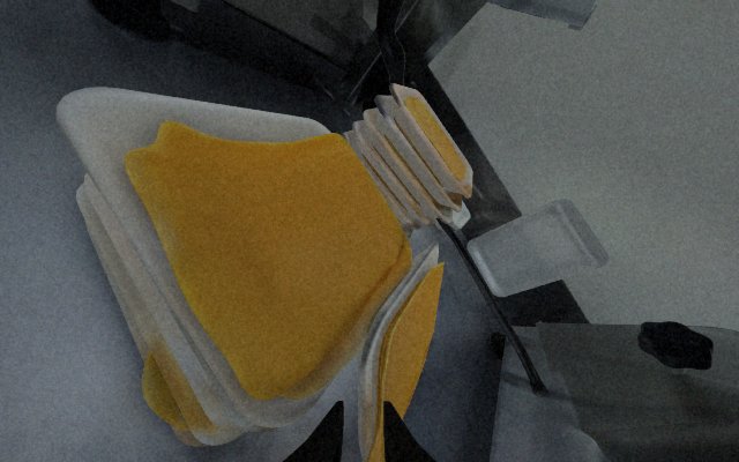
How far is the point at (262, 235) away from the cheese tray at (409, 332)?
139 mm
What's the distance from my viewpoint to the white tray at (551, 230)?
434 mm
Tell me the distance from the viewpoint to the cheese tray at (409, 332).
176 mm
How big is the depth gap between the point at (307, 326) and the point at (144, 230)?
22 mm
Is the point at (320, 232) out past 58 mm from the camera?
yes
